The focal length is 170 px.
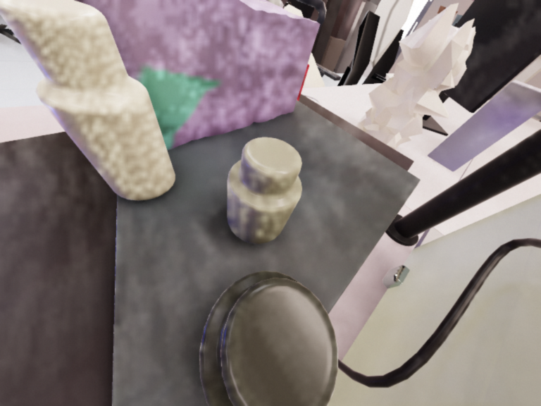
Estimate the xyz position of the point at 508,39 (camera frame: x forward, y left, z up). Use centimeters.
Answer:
(46.4, -66.5, 45.7)

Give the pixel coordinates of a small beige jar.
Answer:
(274,193)

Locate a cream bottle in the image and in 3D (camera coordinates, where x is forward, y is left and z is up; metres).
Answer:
(105,96), at (0.049, 0.049, 0.032)

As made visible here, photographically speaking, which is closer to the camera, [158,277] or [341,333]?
[158,277]

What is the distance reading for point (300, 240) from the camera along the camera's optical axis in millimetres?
86

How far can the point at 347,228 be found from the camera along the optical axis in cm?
9.7

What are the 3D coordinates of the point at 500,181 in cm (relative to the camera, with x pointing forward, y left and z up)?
(18.1, -25.0, 2.3)

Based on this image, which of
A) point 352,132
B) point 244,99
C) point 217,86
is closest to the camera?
point 217,86

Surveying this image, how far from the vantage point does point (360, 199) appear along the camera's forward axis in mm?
116

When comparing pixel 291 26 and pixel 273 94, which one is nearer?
pixel 291 26

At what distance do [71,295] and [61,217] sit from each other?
4.3 centimetres

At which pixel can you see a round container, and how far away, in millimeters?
(291,340), 28 millimeters

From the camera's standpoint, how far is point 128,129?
0.184ft

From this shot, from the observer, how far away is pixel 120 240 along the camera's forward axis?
0.225ft

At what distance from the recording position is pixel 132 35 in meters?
0.065

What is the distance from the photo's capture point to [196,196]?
0.293ft

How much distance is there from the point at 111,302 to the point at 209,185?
6.6 cm

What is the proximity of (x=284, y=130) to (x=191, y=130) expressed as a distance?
79 mm

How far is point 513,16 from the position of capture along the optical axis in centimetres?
46.9
